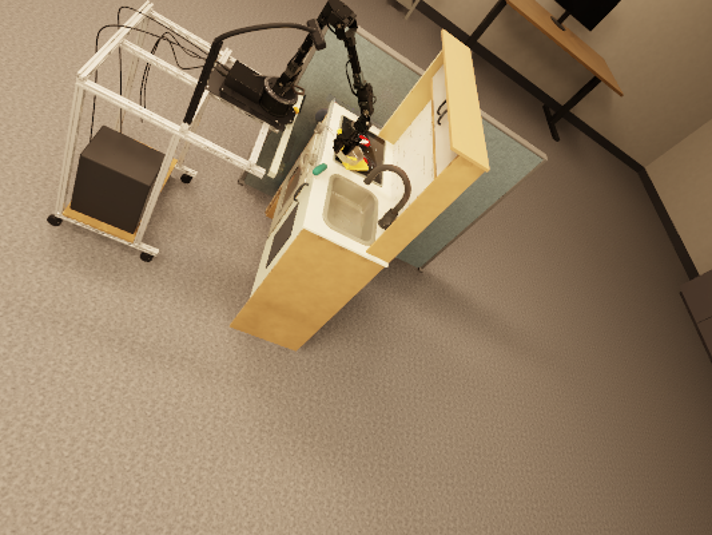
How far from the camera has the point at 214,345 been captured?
5.530 ft

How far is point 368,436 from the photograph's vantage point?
1.811 meters

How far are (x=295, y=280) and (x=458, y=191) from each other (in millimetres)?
602

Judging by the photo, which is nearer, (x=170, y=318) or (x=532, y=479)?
(x=170, y=318)

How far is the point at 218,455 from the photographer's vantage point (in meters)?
1.495

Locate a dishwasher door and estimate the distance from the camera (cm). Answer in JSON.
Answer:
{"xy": [271, 256], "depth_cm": 157.3}

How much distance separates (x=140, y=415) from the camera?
1443mm

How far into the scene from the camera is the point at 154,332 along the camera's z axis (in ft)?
5.250

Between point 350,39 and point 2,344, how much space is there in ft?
4.220

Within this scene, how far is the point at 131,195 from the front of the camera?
151.4cm

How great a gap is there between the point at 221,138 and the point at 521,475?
209.0cm

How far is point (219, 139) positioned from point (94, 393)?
1299mm

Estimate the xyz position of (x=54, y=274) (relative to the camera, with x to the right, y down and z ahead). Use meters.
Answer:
(-0.956, 0.023, 1.533)

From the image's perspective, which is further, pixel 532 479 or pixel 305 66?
pixel 532 479

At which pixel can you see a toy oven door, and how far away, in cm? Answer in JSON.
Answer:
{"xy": [293, 181], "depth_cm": 182.0}

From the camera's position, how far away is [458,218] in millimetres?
2230

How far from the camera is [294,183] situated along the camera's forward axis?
5.804 feet

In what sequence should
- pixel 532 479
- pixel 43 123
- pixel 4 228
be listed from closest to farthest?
pixel 4 228 < pixel 43 123 < pixel 532 479

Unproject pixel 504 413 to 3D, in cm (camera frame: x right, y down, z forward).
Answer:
(72.1, 71.0, 227.5)
